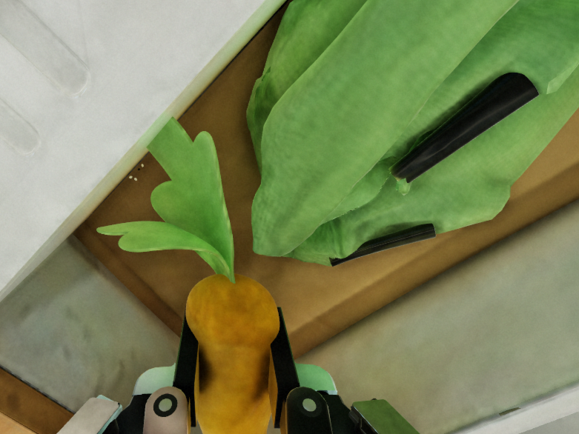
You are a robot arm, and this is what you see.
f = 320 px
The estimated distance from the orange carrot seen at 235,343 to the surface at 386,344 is 98 mm.
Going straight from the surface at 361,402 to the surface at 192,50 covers 100 mm.
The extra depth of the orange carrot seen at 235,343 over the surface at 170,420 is 23 mm.
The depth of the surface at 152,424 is 81 mm.
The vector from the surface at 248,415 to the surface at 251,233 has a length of 84 mm.
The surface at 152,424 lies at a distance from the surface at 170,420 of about 5 mm.
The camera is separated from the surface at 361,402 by 98 mm.
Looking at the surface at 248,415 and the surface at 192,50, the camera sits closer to the surface at 192,50.
